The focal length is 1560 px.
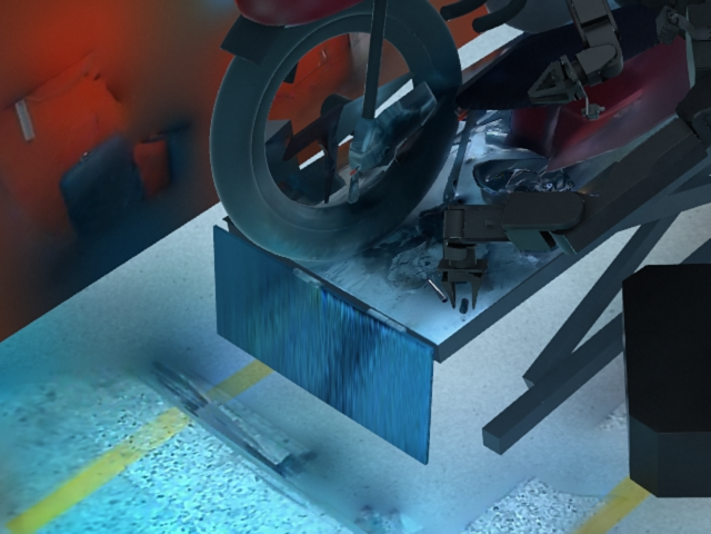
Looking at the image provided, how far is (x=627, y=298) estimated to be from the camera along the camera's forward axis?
12.629ft

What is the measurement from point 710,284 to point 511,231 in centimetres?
95.6

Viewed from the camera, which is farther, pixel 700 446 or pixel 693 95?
pixel 700 446

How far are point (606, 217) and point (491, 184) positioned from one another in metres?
0.615

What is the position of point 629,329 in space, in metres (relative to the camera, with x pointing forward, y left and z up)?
(3.758, -0.661, -0.152)

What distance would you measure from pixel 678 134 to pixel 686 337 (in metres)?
0.819

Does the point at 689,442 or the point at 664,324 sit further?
the point at 664,324

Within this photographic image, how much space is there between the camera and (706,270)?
3898 millimetres

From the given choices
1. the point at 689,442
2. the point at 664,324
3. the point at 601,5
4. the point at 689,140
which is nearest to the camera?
the point at 689,140

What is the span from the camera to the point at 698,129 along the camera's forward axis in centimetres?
301.8

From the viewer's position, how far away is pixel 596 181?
3527 mm

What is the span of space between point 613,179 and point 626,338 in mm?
780

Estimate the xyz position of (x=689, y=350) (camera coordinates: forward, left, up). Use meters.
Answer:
(3.675, -0.788, -0.198)

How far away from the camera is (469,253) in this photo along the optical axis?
128.78 inches

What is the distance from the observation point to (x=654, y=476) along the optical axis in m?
3.569

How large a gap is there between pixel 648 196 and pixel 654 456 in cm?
74.7

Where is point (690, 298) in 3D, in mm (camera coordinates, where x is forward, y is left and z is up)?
(3822, -823, -78)

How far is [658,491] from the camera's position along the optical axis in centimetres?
358.9

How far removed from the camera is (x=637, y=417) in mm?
3521

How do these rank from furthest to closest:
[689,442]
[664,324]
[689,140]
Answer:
1. [664,324]
2. [689,442]
3. [689,140]

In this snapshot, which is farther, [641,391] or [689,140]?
[641,391]

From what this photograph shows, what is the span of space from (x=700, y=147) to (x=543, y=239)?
0.352 m

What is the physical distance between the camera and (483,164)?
3.655 metres
